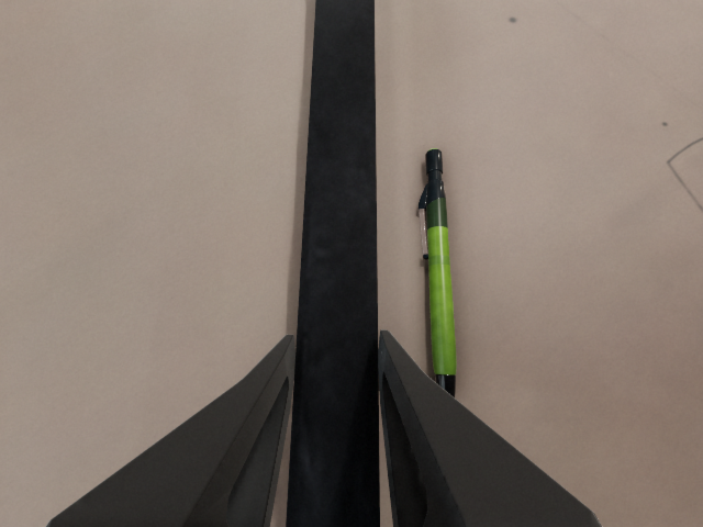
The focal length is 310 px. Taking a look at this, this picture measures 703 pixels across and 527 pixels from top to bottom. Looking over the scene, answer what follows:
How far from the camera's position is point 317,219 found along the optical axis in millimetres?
132

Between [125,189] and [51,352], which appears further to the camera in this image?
[125,189]

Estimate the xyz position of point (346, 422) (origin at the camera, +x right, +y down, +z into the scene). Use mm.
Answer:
(-2, 58, 111)

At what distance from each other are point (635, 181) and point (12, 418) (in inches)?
14.45

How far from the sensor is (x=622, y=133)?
0.195 metres

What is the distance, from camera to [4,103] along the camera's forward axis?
0.212 meters

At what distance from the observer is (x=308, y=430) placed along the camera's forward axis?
0.110 m

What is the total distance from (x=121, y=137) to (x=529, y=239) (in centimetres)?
26.5

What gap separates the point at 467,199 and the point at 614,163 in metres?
0.096

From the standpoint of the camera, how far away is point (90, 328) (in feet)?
0.547

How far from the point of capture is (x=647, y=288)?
0.547 feet

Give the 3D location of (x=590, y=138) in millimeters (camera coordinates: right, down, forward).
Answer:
(151, -79, 194)

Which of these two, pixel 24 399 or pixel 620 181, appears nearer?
pixel 24 399

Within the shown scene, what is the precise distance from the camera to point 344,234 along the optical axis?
13.0 cm

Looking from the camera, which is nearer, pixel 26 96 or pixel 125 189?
pixel 125 189

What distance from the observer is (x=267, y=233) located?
18.1cm

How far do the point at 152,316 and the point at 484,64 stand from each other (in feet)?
0.875
